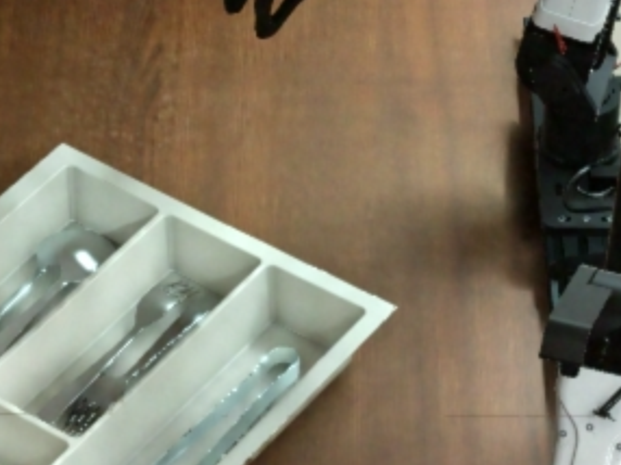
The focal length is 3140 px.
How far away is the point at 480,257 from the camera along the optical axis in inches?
101.04

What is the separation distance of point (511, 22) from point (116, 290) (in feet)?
1.65

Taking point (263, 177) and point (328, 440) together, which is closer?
point (328, 440)

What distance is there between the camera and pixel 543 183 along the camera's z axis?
2567 millimetres

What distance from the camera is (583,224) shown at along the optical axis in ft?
8.30

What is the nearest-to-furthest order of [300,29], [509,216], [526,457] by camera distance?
[526,457] → [509,216] → [300,29]

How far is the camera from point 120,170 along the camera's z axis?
263.7cm

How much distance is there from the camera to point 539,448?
241.1 cm

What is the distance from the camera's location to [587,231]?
2531mm

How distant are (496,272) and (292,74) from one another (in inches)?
11.70

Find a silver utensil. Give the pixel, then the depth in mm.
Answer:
(109, 387), 2422 mm

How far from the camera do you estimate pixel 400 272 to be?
2551 millimetres

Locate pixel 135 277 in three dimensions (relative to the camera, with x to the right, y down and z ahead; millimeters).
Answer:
(-140, 36, 2510)

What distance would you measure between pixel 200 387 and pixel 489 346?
0.23 metres

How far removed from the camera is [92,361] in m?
2.47

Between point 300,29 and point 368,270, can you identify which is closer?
point 368,270

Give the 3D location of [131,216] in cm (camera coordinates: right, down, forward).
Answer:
(-14.5, -1.3, 254.9)

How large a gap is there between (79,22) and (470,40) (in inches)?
13.62
